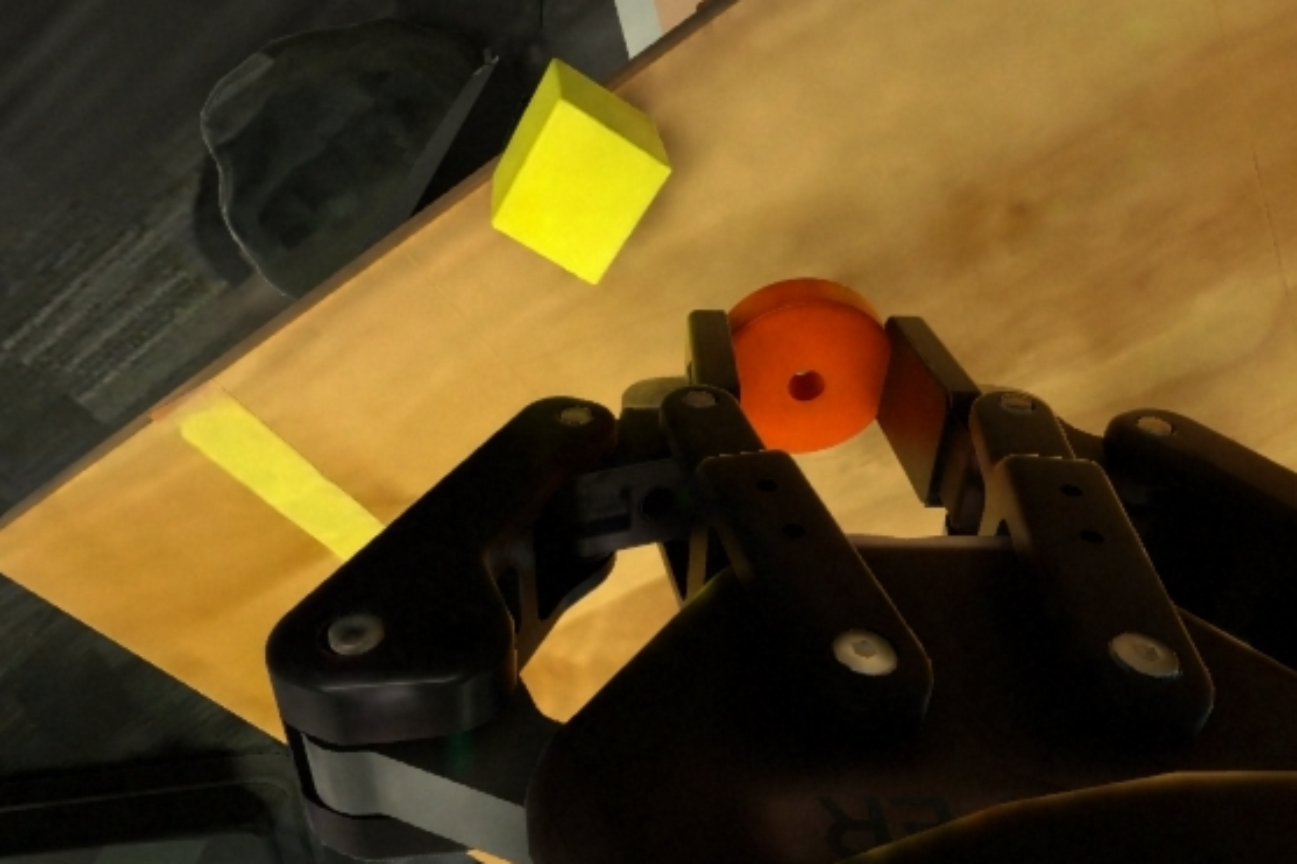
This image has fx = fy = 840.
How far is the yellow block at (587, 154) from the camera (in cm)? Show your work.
True size: about 4.2 cm
Endpoints: (534, 248), (621, 98)
Apparent size = sqrt((621 - 534)^2 + (248 - 98)^2) = 173 px
Distance = focal length * true size / apparent size = 840 * 4.2 / 173 = 20.4 cm
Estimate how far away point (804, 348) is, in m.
0.16
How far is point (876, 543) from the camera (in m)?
0.10
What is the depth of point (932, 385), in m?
0.14
